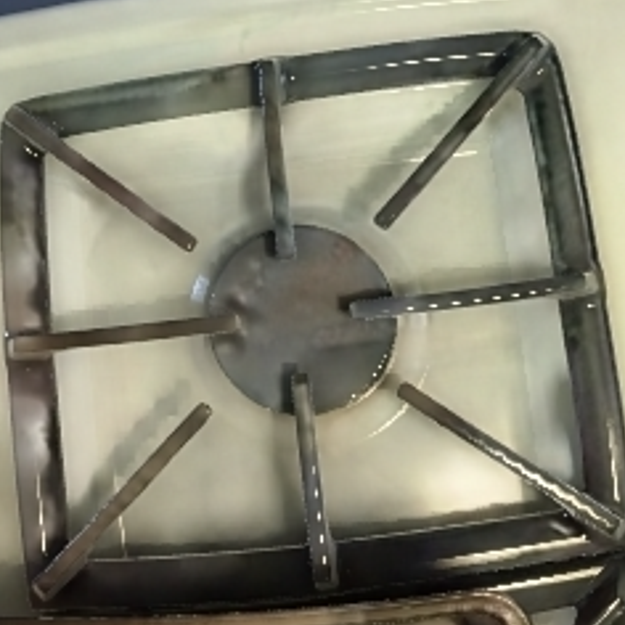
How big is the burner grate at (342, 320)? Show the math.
Physical span ≈ 25.4 cm
Edge pixels: (5, 359), (605, 291)
Span in the image = √((605 − 5)² + (359 − 291)²) = 604 px
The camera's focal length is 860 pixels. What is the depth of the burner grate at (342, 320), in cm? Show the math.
Distance = focal length × physical span / span in the image = 860 × 25.4 / 604 = 36.2 cm
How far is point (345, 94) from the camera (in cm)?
37.9
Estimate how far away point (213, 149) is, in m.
0.394
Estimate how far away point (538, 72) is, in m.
0.368
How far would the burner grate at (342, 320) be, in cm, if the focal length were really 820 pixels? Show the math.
Distance = focal length × physical span / span in the image = 820 × 25.4 / 604 = 34.5 cm
